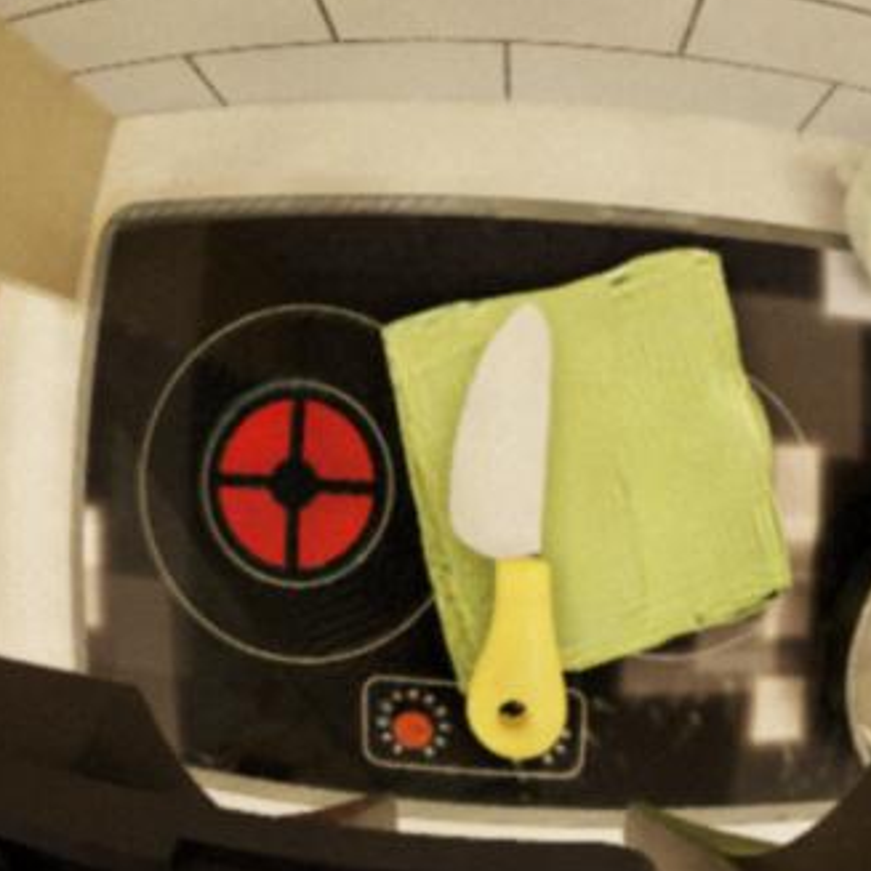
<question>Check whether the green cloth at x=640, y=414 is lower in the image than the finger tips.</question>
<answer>No</answer>
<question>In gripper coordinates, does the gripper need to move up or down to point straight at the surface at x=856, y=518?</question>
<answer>Up</answer>
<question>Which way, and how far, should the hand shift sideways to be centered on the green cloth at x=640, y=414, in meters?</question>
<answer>Right 0.035m</answer>
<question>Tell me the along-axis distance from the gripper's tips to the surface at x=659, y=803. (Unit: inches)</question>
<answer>1.7in</answer>
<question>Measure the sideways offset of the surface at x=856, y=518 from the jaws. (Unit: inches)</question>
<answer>Right 4.2in</answer>
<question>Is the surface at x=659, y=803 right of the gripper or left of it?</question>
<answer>Right</answer>
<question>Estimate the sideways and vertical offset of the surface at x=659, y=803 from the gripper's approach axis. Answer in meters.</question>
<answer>Right 0.044m and down 0.049m</answer>
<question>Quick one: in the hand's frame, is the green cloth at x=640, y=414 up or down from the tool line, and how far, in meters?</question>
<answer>Up 0.066m</answer>
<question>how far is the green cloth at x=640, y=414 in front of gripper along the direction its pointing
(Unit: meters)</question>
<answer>0.084m</answer>
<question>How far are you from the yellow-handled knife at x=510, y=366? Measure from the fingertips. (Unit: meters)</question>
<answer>0.116m</answer>
